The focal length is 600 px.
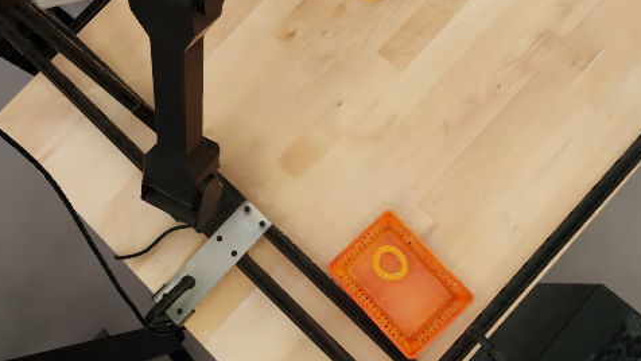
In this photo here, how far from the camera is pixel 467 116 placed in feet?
2.731

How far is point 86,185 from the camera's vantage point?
2.892 feet

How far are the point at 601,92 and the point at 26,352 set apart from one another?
1635mm

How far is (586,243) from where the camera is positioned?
1.588m

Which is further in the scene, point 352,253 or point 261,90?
point 261,90

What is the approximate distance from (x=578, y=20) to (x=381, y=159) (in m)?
0.341

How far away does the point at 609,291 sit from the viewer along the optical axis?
104.5 centimetres

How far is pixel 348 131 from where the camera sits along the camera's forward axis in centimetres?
84.9

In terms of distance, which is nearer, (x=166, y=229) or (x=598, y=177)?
(x=598, y=177)

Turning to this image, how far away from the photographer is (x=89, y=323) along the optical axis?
170.5 cm

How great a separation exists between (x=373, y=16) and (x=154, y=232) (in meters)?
0.447

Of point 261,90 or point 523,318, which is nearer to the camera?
point 261,90

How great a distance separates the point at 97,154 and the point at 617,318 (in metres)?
0.897

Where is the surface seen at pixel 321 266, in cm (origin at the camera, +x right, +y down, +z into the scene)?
(0.1, 11.7, 82.2)

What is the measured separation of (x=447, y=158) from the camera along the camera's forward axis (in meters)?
0.826

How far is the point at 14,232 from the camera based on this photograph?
177.6cm

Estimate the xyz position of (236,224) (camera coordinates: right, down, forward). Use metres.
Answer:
(-0.115, 0.060, 0.819)

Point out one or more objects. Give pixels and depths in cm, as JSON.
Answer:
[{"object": "orange basket", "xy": [400, 306], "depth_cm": 79.8}]
